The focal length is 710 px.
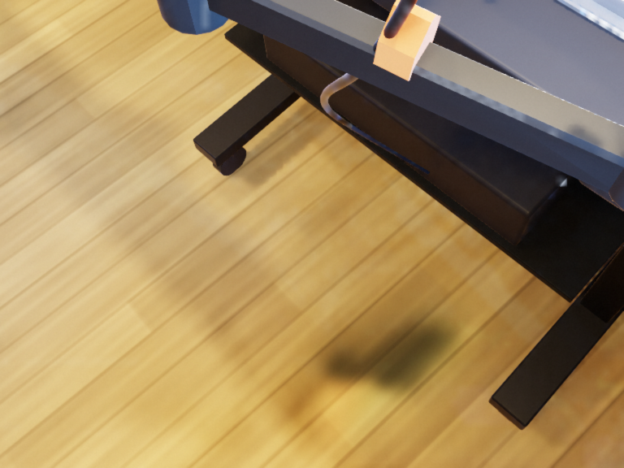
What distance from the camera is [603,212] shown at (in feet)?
3.191

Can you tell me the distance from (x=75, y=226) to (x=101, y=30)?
54.0cm

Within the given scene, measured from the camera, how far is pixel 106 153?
1548 mm

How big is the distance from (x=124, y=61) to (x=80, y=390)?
0.785m

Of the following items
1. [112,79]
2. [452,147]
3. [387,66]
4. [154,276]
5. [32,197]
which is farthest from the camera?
[112,79]

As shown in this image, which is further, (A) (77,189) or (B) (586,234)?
(A) (77,189)

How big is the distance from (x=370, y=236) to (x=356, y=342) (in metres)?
0.224

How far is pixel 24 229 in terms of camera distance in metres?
1.474

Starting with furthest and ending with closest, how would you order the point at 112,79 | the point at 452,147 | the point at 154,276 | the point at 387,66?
the point at 112,79, the point at 154,276, the point at 452,147, the point at 387,66

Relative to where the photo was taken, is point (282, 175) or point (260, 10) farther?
point (282, 175)

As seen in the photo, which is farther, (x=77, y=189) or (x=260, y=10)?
(x=77, y=189)

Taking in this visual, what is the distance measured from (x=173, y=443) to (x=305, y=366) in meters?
0.272

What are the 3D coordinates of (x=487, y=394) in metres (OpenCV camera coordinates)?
(0.312, 0.285, 1.252)

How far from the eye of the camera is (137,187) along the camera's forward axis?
1.503 meters

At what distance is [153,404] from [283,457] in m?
0.260

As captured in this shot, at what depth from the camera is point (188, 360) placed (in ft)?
4.329

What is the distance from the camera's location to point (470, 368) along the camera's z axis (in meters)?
1.276

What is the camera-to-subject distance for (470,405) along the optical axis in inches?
49.03

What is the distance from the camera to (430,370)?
1279 millimetres

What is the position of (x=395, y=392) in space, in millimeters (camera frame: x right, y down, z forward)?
(149, 285, 1265)

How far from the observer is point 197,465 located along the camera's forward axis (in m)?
1.231

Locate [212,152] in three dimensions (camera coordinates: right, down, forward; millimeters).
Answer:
(-195, -160, 1380)

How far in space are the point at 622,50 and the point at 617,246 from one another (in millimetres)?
529
